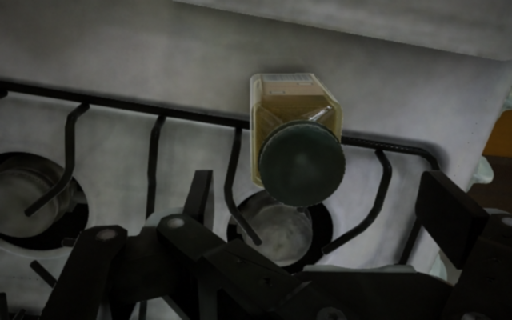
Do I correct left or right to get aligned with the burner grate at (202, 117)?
left

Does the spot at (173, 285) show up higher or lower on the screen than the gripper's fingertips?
lower

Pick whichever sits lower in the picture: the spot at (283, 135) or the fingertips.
the fingertips

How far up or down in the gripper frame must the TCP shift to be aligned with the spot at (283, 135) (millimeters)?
up by 15 mm

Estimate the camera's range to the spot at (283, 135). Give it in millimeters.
178 mm

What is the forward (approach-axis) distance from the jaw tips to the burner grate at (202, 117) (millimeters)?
127 mm

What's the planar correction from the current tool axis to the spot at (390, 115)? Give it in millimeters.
right by 83 mm, then down by 11 mm

